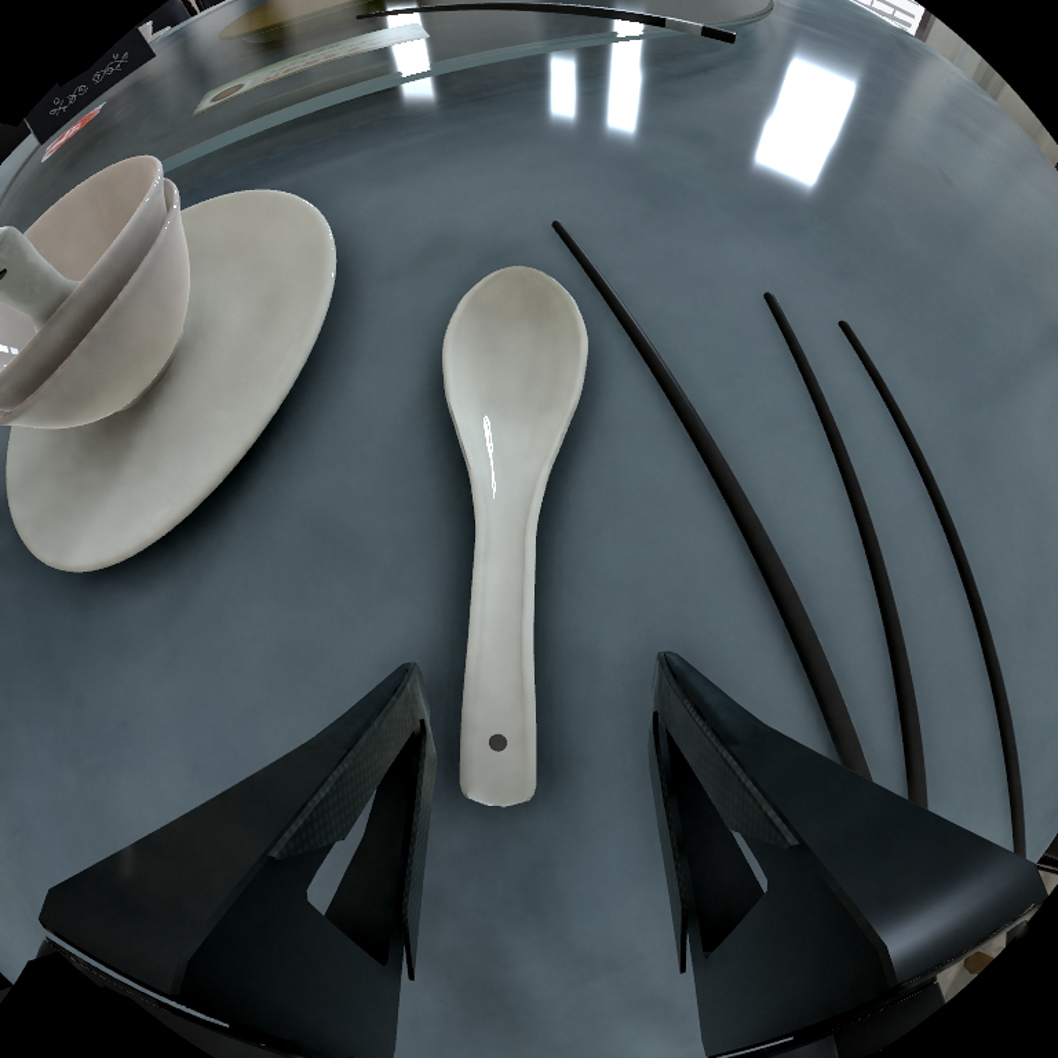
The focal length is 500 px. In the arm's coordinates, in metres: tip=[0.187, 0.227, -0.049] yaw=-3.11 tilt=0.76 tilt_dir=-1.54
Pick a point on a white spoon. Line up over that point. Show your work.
White spoon: at (511, 420)
Where the gripper would land: (537, 683)
Gap right in the image ≈ -0.005 m
Gap up in the image ≈ 0.074 m
Image right, in the arm's axes = (cos(yaw), sin(yaw)) = (cos(-3.11), sin(-3.11)) = (-1.000, -0.032)
Image up, in the arm's axes = (-sin(yaw), cos(yaw)) = (0.032, -1.000)
Move = gap right * image right + gap up * image up = -0.005 * (-1.000, -0.032) + 0.074 * (0.032, -1.000) = (0.007, -0.074) m
Target = tip + move = (0.187, 0.227) + (0.007, -0.074) = (0.194, 0.153) m
Distance to move = sqrt(0.007^2 + (-0.074)^2) = 0.074 m
Lined up before moving (within 0.02 m)? 0.074 >= 0.02, so no
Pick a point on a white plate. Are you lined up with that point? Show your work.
White plate: at (91, 509)
Where the gripper would land: (537, 683)
Gap right in the image ≈ -0.162 m
Gap up in the image ≈ 0.055 m
Image right, in the arm's axes = (cos(yaw), sin(yaw)) = (cos(-3.11), sin(-3.11)) = (-1.000, -0.032)
Image up, in the arm's axes = (-sin(yaw), cos(yaw)) = (0.032, -1.000)
Move = gap right * image right + gap up * image up = -0.162 * (-1.000, -0.032) + 0.055 * (0.032, -1.000) = (0.164, -0.050) m
Target = tip + move = (0.187, 0.227) + (0.164, -0.050) = (0.351, 0.177) m
Distance to move = sqrt(0.164^2 + (-0.050)^2) = 0.171 m
Lined up (within 0.02 m)? 0.171 >= 0.02, so no
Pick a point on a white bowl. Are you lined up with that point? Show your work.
White bowl: at (148, 310)
Where the gripper would land: (537, 683)
Gap right in the image ≈ -0.117 m
Gap up in the image ≈ 0.107 m
Image right, in the arm's axes = (cos(yaw), sin(yaw)) = (cos(-3.11), sin(-3.11)) = (-1.000, -0.032)
Image up, in the arm's axes = (-sin(yaw), cos(yaw)) = (0.032, -1.000)
Move = gap right * image right + gap up * image up = -0.117 * (-1.000, -0.032) + 0.107 * (0.032, -1.000) = (0.120, -0.103) m
Target = tip + move = (0.187, 0.227) + (0.120, -0.103) = (0.307, 0.124) m
Distance to move = sqrt(0.120^2 + (-0.103)^2) = 0.158 m
Lined up (within 0.02 m)? 0.158 >= 0.02, so no
